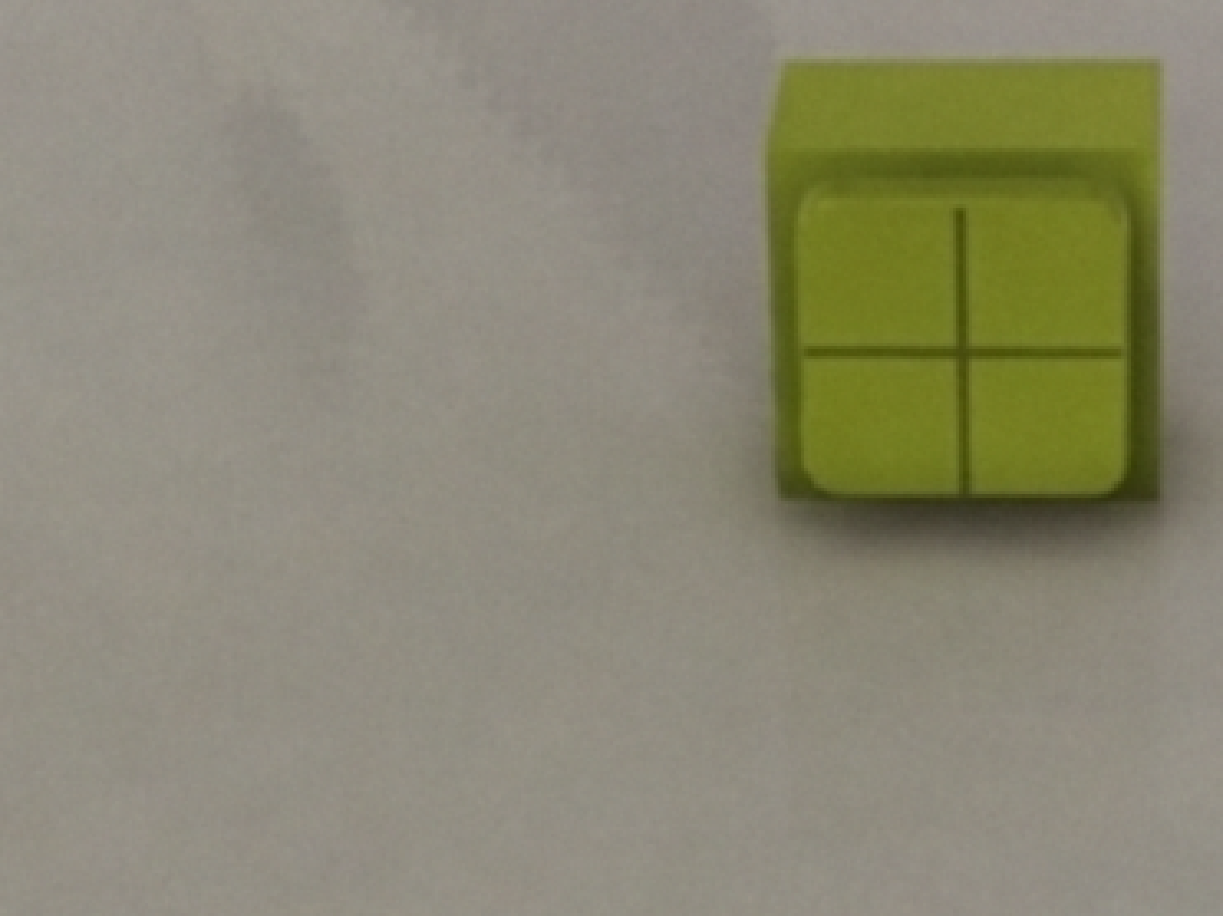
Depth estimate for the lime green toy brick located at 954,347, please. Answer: approx. 379 millimeters
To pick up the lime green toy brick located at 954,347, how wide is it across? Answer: approx. 32 millimeters
